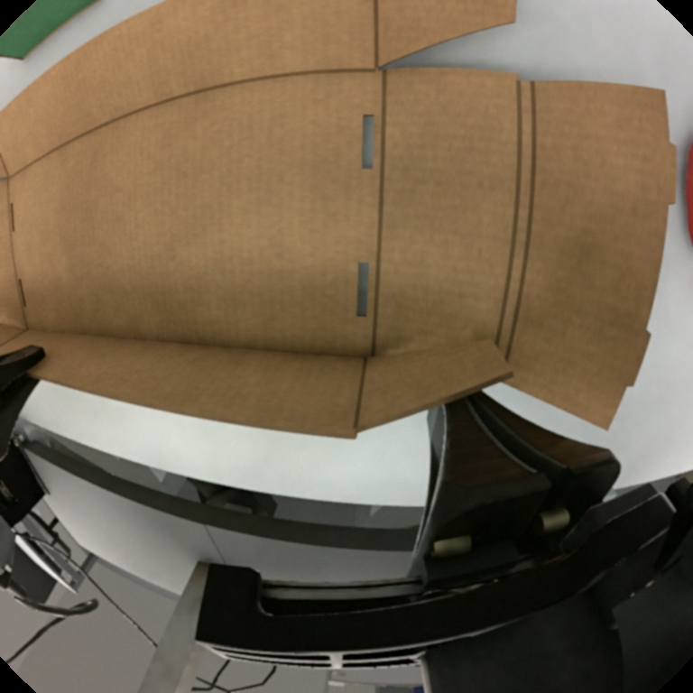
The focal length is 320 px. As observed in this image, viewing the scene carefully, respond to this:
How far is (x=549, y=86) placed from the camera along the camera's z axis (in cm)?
7.5

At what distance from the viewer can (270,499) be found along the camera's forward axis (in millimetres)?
317

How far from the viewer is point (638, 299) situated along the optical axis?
0.249 feet

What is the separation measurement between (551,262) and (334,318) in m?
0.097

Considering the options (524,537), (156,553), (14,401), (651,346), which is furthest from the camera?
(156,553)

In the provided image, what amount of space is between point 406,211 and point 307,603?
13.4cm

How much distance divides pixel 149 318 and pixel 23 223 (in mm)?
158

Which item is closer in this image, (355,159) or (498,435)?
(498,435)

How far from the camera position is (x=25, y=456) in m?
0.233

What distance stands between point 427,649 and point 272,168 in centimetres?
16.5

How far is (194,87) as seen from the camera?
106mm

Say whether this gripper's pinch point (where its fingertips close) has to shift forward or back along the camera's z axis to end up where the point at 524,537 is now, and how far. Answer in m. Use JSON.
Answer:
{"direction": "back", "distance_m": 0.062}

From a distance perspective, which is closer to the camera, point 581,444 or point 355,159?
point 581,444

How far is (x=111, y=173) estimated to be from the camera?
0.419ft

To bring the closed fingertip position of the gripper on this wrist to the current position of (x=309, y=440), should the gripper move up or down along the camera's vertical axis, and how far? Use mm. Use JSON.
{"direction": "down", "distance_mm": 36}

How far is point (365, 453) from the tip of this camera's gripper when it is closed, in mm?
78

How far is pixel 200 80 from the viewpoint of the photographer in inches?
4.09

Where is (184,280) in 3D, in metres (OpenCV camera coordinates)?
(-0.084, -0.034, 0.149)

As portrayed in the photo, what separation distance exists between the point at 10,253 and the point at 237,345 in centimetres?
24.0

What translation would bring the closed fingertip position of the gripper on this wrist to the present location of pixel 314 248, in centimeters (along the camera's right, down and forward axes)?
(-5.5, -6.3, 1.2)

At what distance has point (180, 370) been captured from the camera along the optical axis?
13.7 centimetres

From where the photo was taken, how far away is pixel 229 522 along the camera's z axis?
206 millimetres

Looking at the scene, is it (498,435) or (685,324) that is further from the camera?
(685,324)

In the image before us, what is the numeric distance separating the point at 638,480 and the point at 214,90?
0.394m

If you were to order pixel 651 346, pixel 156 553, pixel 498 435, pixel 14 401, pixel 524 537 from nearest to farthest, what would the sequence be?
pixel 524 537 < pixel 498 435 < pixel 14 401 < pixel 651 346 < pixel 156 553

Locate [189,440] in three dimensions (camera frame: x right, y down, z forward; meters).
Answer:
(-0.110, 0.066, 0.200)

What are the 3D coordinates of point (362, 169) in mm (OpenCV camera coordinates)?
(7, -74, 120)
